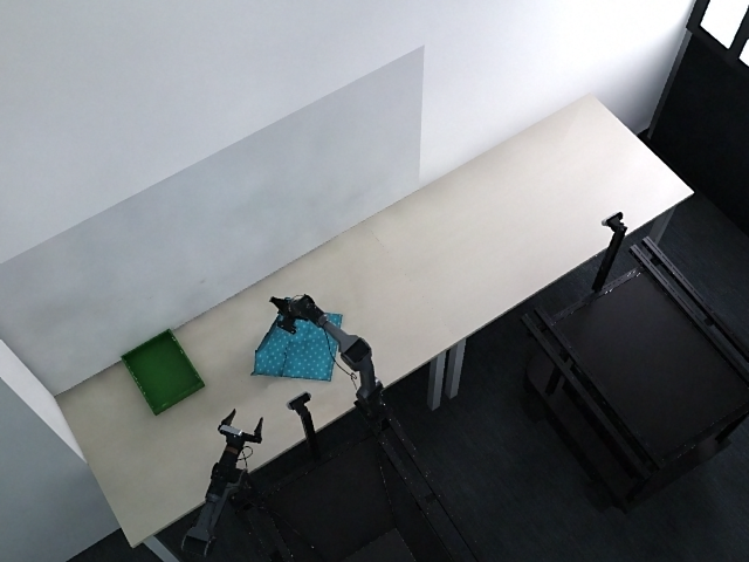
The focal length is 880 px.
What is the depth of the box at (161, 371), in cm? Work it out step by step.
Real span ≈ 22.3 cm
Edges: (138, 386), (187, 356)
Apparent span = √((187 - 138)² + (386 - 356)²) = 57 px
Depth = focal length · real span / apparent span = 880 · 22.3 / 57 = 344.3 cm
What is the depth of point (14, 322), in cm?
299.9
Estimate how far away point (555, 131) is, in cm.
409.1
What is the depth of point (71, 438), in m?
3.33
